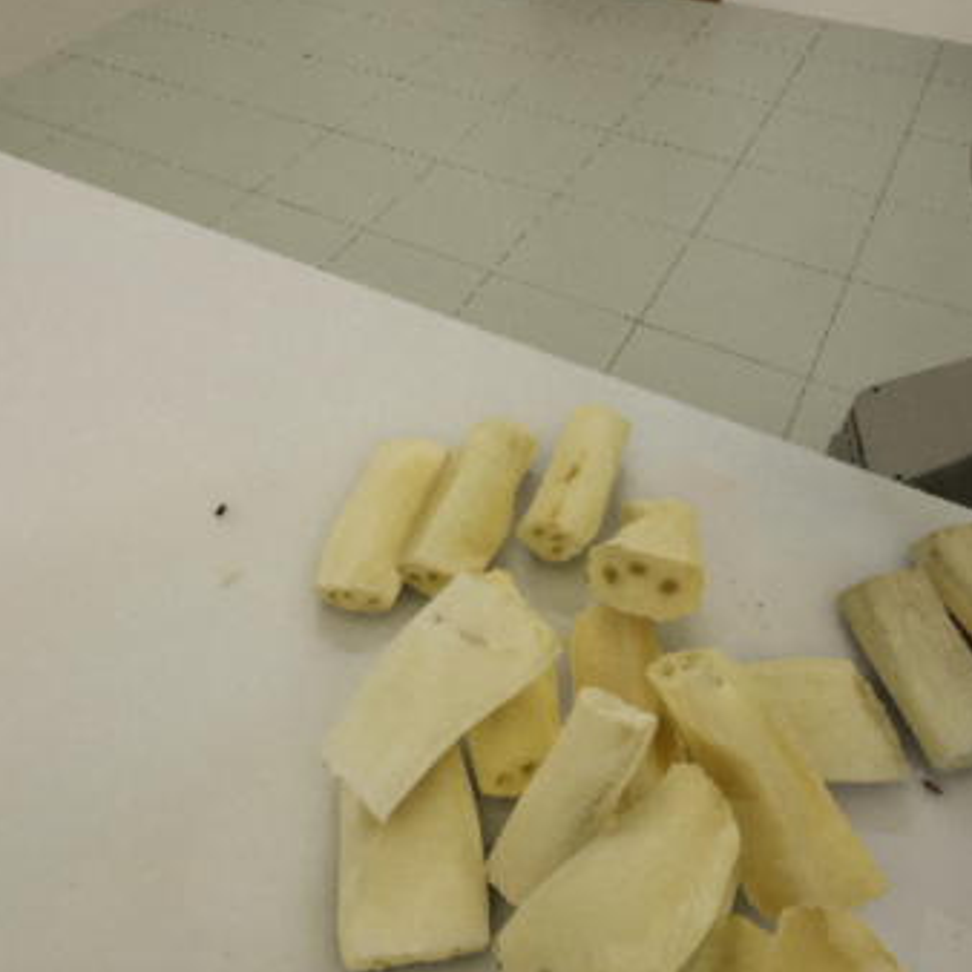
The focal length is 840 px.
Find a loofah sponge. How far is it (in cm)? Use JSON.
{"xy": [389, 705], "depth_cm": 48.5}
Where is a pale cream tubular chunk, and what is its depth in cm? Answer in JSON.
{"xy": [582, 772], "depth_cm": 44.0}
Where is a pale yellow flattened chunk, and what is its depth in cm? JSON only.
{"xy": [645, 927], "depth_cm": 40.8}
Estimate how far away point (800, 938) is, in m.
0.358
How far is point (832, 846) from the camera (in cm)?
45.1
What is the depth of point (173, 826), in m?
0.536
